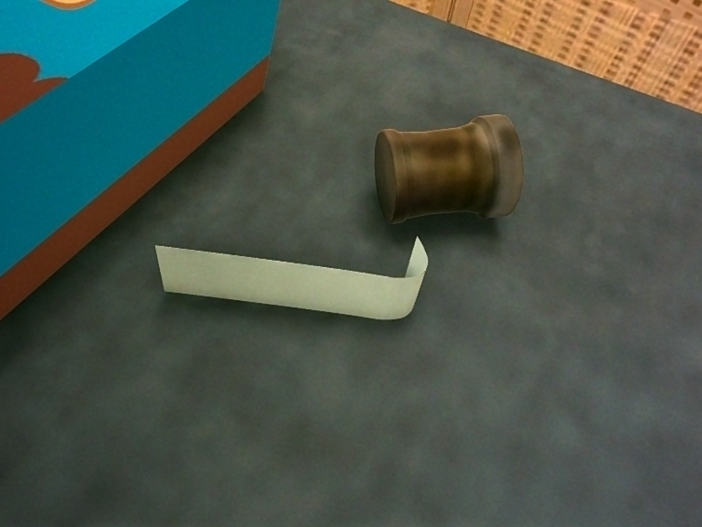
Compute the depth of the off-white strip @ (244, 277) in camera coordinates. In cm, please.
About 14.6 cm.
Check whether the distance from the camera to the dark brown stopper @ (486, 166) exceeds 10 cm. (Y/N)
Y.
Along the viewing direction, how far away is the point at (39, 165), in cm?
About 12.8 cm.
Estimate how far from the lens the point at (45, 136) is. In cm, please.
About 12.5 cm.
From the viewpoint of this shot, is the point at (100, 94) under 9 cm away? (Y/N)
N.
Let me check the distance from the dark brown stopper @ (486, 166) to the off-white strip @ (244, 277). In cm, please.
About 6.9 cm.
closest to cam between the point at (81, 62) and the point at (359, 298)?
The point at (81, 62).
